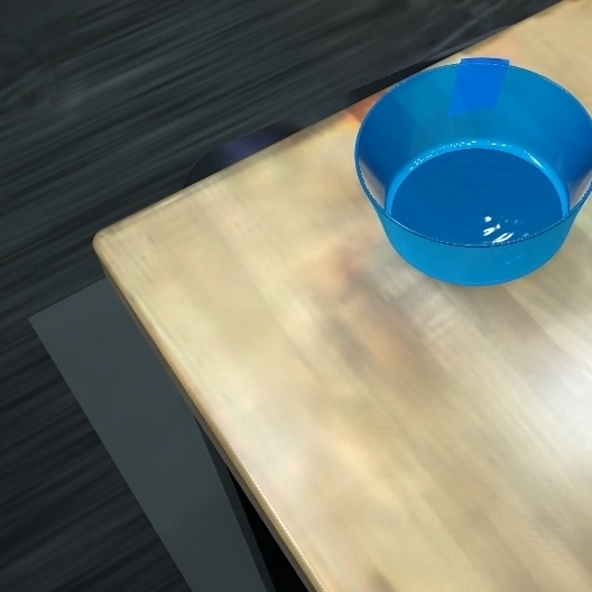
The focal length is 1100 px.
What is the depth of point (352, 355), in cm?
53.0
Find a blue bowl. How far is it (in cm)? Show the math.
Location: (479, 211)
Endpoints: (434, 68), (535, 269)
Apparent size = sqrt((535 - 434)^2 + (269 - 68)^2) = 225 px
Real size ≈ 11.9 cm
Depth = focal length * real size / apparent size = 1100 * 11.9 / 225 = 58.2 cm
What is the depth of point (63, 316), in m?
1.736
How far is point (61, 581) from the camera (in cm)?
149.6
